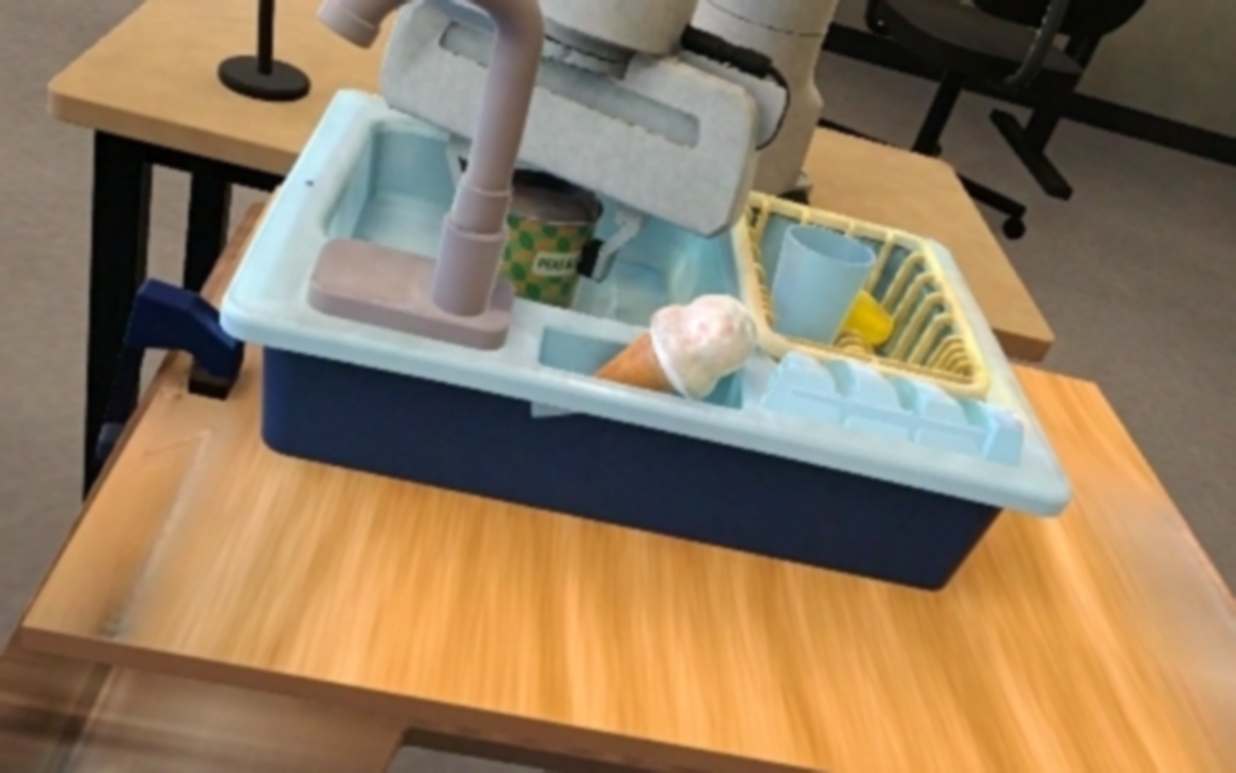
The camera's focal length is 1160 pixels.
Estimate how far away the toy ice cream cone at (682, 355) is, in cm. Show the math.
Real span ≈ 3.9 cm
Opposite edges: (651, 324), (714, 387)
Apparent span = √((714 − 651)² + (387 − 324)²) = 89 px
Distance from the camera = focal length × real span / apparent span = 1160 × 3.9 / 89 = 50.8 cm
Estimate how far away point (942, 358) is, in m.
0.623
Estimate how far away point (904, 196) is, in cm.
113.4
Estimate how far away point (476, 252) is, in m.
0.480
